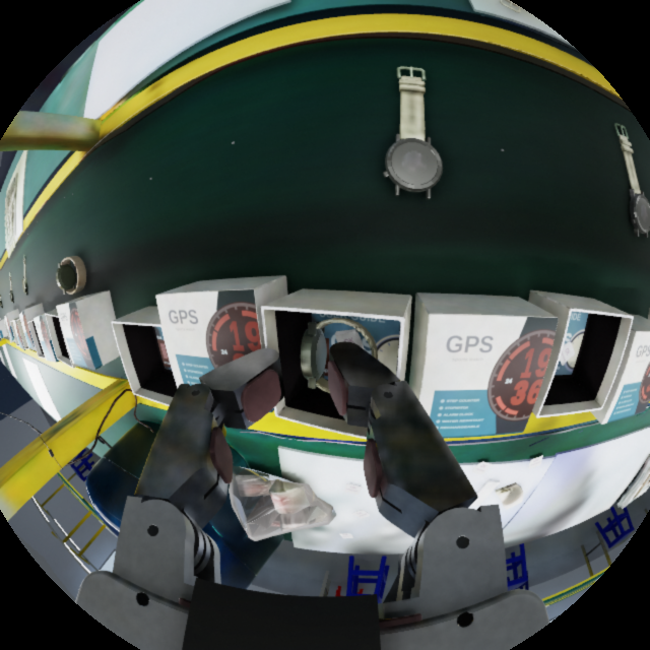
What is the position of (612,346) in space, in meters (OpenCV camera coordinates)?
(0.263, 0.020, 0.127)

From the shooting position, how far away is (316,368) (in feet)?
0.638

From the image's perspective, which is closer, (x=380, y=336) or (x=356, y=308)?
(x=356, y=308)

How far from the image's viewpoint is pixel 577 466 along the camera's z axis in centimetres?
20.9

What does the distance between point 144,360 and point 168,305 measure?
136 millimetres

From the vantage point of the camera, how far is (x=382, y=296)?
0.187 metres

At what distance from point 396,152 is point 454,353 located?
0.496 feet

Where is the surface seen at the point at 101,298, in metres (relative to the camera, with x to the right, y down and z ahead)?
(-0.318, -0.038, 0.267)

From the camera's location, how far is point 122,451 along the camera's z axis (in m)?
0.271

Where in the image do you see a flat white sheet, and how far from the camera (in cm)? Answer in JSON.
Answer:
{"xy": [538, 516], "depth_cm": 25.3}

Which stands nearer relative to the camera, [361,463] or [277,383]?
[277,383]

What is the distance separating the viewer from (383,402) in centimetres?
12.1

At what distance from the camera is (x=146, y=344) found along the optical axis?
26.7cm

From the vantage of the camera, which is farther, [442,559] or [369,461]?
[369,461]

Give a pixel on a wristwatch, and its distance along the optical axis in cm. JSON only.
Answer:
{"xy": [418, 170], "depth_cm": 16.0}

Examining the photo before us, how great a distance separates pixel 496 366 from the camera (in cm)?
14.6

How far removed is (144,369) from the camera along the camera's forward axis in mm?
263

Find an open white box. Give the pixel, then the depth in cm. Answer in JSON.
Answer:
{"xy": [149, 383], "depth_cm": 26.6}

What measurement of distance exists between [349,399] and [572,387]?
243mm

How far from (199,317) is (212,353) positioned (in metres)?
0.031

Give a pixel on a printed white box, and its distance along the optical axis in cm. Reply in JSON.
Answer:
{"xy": [99, 349], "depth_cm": 26.3}
